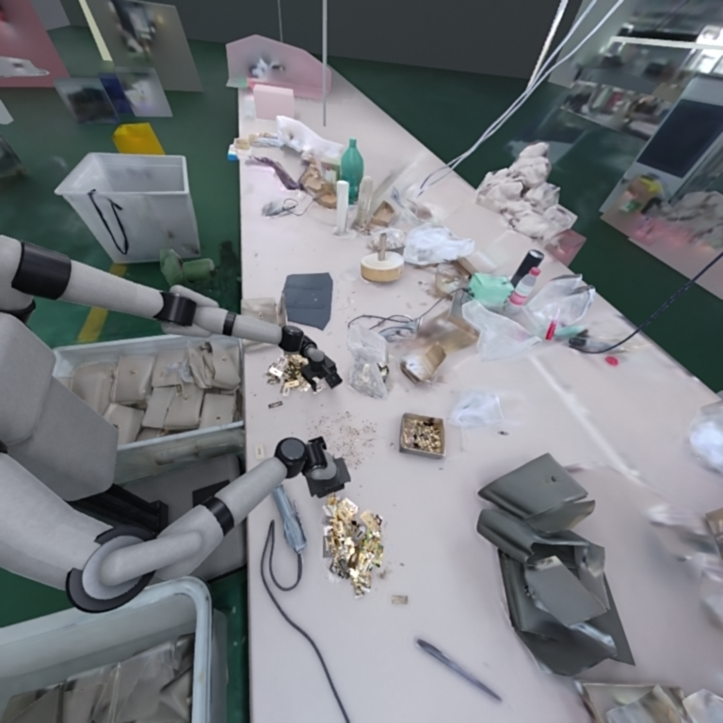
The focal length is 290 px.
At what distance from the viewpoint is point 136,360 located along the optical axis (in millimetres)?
1381

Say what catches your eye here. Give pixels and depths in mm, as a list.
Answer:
- grey green slab [536, 493]: 771 mm
- dark blue-grey sheet [306, 302]: 1292 mm
- small translucent bag [473, 409]: 998 mm

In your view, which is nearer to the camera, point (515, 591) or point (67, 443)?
point (67, 443)

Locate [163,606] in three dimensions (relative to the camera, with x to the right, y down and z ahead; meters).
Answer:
(-0.561, 0.694, 0.820)

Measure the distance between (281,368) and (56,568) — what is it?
754 mm

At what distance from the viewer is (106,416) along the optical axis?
1.210 metres

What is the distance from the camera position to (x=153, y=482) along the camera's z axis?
1.261 meters

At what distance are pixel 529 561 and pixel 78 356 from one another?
1872 millimetres

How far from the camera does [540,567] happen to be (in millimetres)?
654

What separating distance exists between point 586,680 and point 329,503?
65.7 cm

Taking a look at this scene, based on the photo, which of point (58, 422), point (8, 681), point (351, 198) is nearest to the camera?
point (58, 422)

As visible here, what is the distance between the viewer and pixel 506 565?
71.2 centimetres

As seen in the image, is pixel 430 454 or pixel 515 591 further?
pixel 430 454

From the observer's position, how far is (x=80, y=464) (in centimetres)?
59.1

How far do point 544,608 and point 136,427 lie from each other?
5.004ft

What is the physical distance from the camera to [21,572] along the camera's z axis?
0.313 m

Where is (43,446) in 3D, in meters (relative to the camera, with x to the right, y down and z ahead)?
(-0.563, 0.151, 0.514)

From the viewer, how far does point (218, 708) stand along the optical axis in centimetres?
86.6
